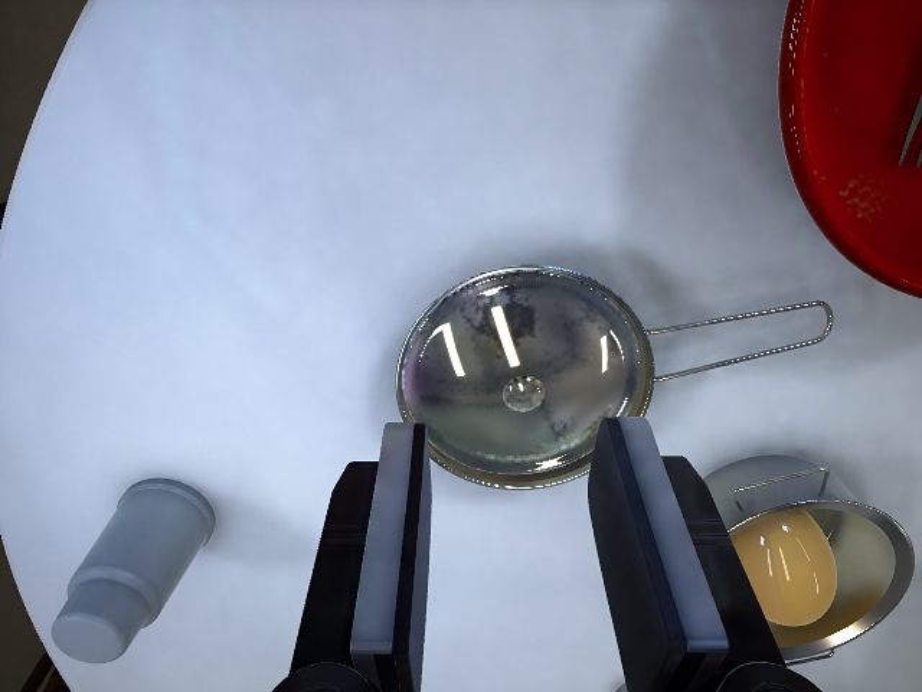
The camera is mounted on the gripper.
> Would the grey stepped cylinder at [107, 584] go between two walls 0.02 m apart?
No.
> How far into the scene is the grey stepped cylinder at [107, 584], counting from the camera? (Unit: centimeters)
About 23.1 cm.
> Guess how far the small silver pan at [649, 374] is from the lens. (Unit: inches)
About 8.8 in.
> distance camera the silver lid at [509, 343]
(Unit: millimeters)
About 208 mm.
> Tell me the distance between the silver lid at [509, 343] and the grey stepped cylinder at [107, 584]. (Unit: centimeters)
About 18.7 cm.
